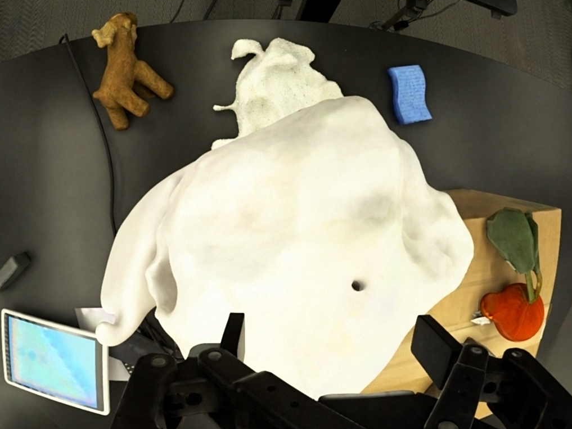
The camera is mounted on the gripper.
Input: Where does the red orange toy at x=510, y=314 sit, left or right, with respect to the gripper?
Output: Right.
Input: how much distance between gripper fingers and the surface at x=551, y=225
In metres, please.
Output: About 0.42 m.
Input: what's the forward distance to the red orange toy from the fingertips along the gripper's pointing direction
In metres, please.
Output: About 0.15 m.
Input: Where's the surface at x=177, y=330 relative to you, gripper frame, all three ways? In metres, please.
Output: 0.12 m to the left / 0.07 m down / 0.12 m forward.
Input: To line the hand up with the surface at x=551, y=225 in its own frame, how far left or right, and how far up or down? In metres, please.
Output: 0.37 m to the right / 0.03 m up.
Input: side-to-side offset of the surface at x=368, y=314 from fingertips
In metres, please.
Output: 0.05 m to the right.
